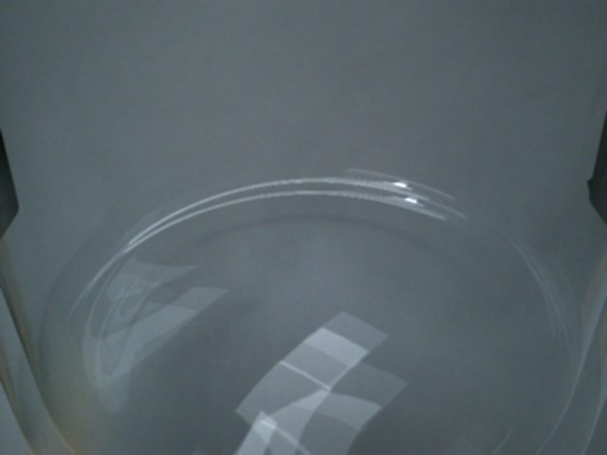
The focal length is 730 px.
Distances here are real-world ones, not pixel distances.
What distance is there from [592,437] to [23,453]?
0.279ft

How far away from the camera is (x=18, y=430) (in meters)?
0.116

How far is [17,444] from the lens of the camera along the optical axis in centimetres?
11.4

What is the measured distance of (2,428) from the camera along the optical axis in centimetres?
11.7

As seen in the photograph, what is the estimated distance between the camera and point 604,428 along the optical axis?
10.5 centimetres

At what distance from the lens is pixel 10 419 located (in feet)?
0.388

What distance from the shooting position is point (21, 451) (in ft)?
0.371

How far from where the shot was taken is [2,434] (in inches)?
4.57

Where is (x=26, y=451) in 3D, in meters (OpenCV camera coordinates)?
(-0.043, 0.035, 0.113)

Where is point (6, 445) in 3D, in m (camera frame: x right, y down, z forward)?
(-0.047, 0.034, 0.114)

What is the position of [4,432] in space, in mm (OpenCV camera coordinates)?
(-48, 33, 116)

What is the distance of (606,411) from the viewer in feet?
0.352

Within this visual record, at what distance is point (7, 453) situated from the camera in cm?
11.3
